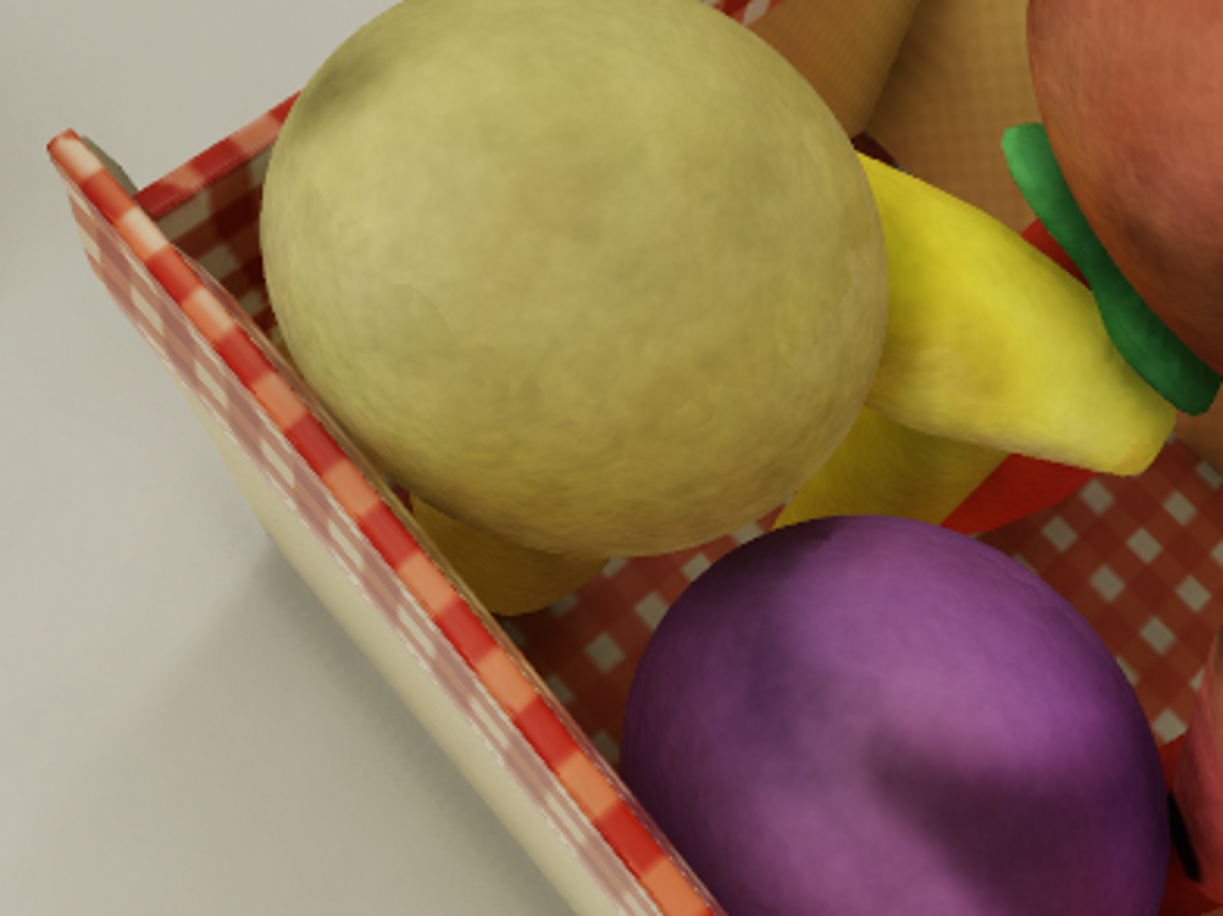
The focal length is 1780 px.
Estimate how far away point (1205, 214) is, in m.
0.178
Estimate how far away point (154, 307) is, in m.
0.192
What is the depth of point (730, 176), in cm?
16.5
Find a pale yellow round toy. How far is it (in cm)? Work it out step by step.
Pixel: (674, 364)
Edges: (389, 9), (766, 512)
Size in the image = √((766 - 389)² + (512 - 9)²) = 629 px
Physical size ≈ 6.1 cm
Depth = focal length · physical size / size in the image = 1780 · 6.1 / 629 = 17.3 cm
